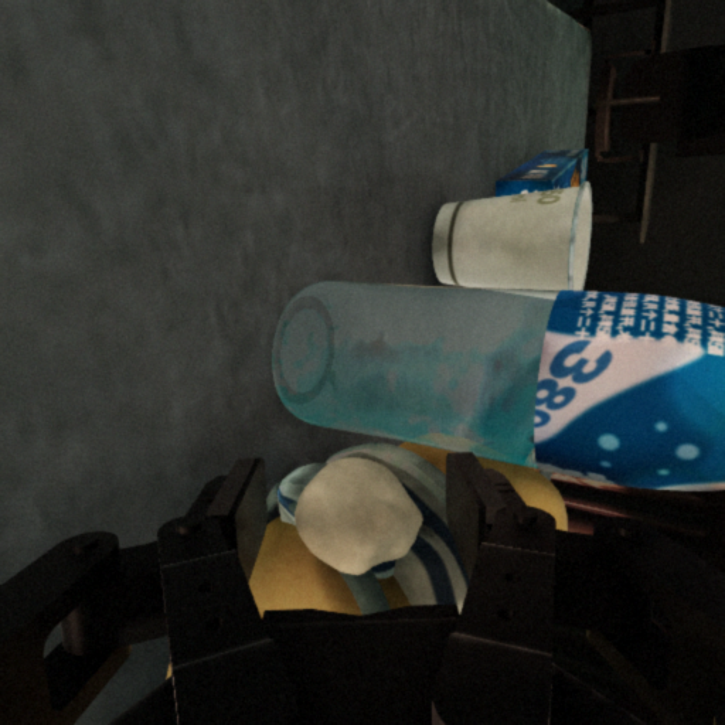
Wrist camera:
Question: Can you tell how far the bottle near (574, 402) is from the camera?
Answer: 15.2 cm

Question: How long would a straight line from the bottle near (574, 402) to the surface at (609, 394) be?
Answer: 0.9 cm

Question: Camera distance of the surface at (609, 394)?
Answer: 14.7 cm

